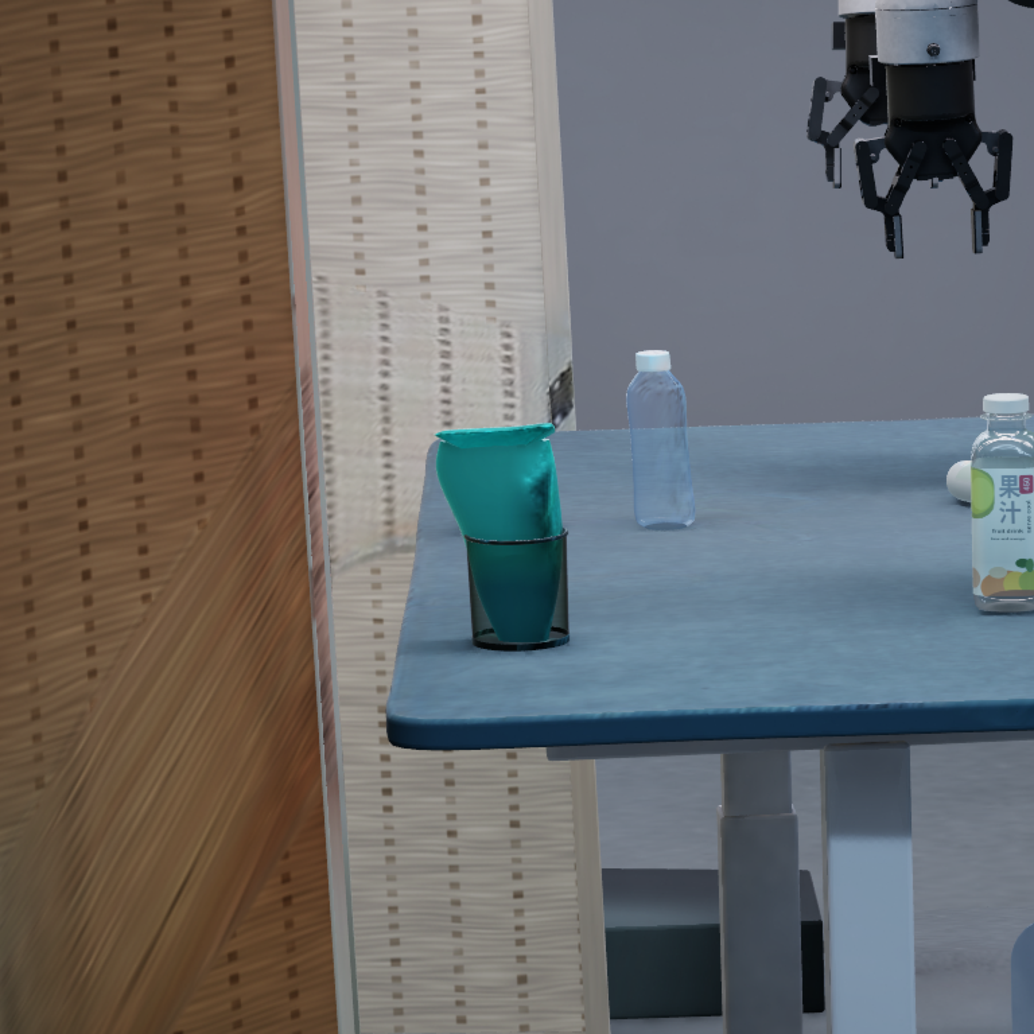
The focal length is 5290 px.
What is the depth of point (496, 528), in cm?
441.4
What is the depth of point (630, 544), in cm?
488.6
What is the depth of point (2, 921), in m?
3.911
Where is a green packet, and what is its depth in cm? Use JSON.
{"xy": [493, 471], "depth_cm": 441.4}
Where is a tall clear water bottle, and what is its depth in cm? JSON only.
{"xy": [664, 419], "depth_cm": 492.9}
